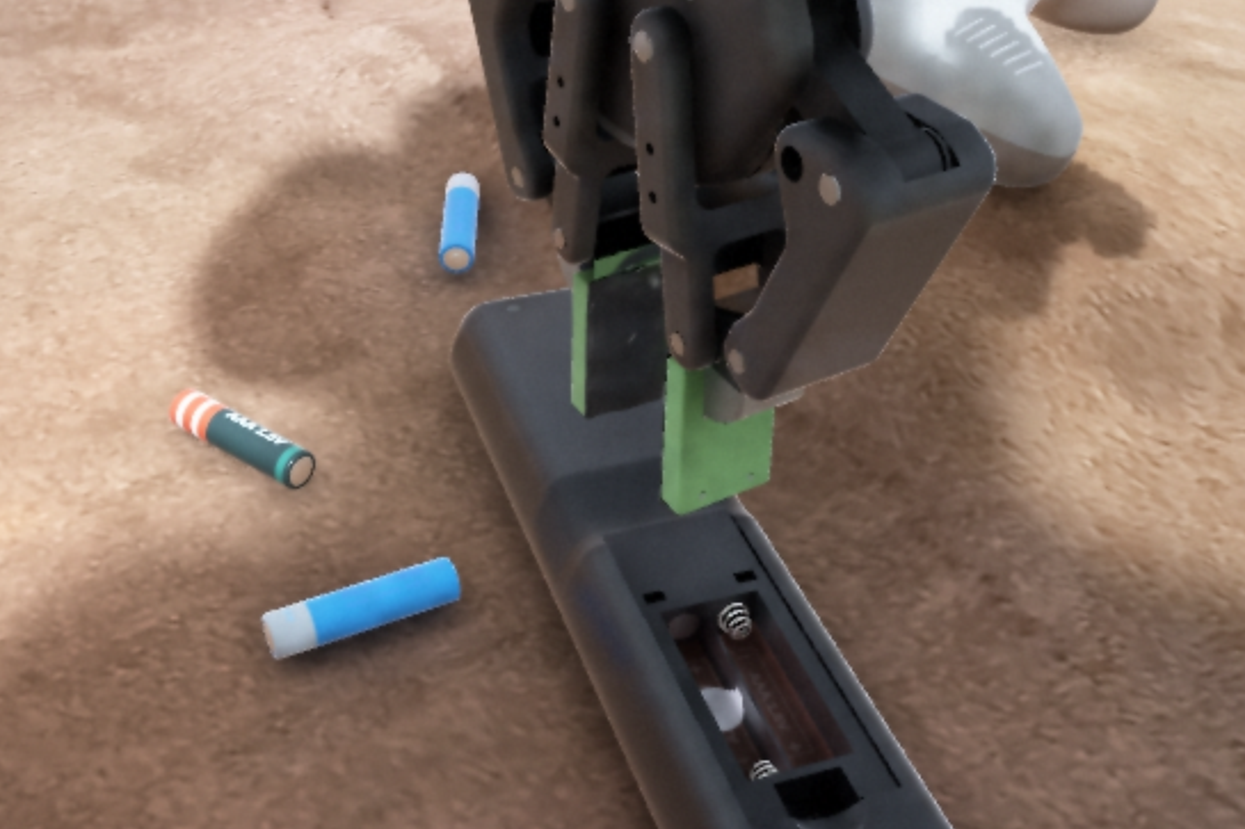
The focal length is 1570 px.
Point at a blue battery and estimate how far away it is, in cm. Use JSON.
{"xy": [391, 590], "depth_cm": 34.8}
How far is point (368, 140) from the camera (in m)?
0.53
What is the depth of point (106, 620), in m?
0.35
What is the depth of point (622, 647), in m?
0.32
